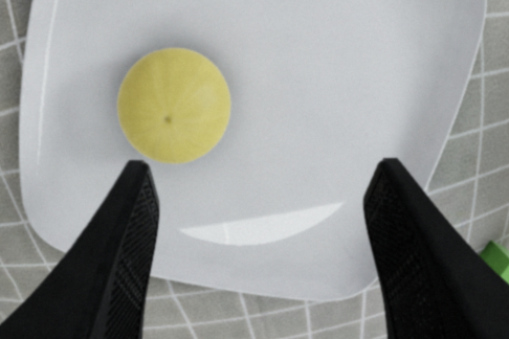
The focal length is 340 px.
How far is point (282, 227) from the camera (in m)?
0.204
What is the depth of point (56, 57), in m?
0.164
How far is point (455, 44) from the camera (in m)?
0.163
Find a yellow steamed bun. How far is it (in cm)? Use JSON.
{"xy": [164, 91], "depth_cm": 13.8}
